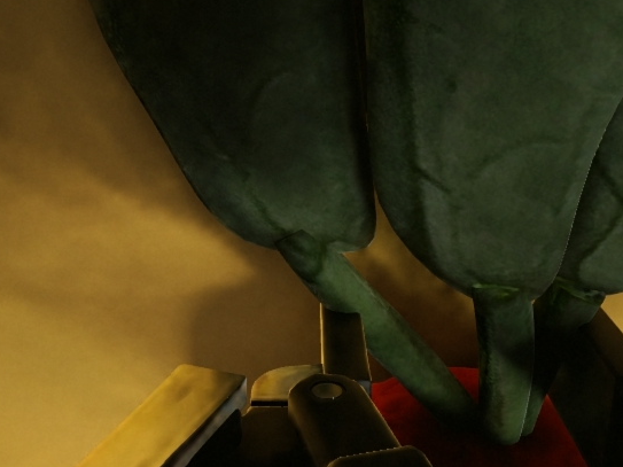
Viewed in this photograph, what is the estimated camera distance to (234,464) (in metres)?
0.12

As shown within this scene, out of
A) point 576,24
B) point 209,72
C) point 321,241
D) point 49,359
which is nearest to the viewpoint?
point 576,24

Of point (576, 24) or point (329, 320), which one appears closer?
point (576, 24)

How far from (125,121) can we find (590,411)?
3.91 inches

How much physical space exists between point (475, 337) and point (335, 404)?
0.08 m

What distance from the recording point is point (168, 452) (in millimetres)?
103

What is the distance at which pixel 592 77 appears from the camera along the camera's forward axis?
0.11m

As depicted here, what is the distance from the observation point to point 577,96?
11.5 cm

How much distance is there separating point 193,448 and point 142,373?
0.11 meters

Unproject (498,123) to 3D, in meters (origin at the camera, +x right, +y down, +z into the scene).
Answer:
(0.027, -0.016, 0.120)

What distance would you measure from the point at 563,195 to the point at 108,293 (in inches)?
4.32

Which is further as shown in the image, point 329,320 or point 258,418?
point 329,320

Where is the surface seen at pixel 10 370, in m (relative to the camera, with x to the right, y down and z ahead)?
(-0.079, 0.036, 0.217)

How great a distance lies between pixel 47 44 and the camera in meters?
0.15

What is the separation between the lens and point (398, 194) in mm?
134

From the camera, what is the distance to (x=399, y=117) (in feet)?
0.41

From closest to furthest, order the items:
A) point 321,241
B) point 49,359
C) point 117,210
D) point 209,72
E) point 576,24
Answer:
point 576,24 < point 209,72 < point 321,241 < point 117,210 < point 49,359

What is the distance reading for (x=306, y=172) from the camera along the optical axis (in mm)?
141

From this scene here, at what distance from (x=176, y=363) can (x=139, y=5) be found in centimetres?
10.6

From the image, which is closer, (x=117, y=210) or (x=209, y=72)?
(x=209, y=72)

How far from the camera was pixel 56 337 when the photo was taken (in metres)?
0.21

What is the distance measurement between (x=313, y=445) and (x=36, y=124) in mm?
90

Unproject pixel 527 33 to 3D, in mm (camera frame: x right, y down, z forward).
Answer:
(28, -26, 110)
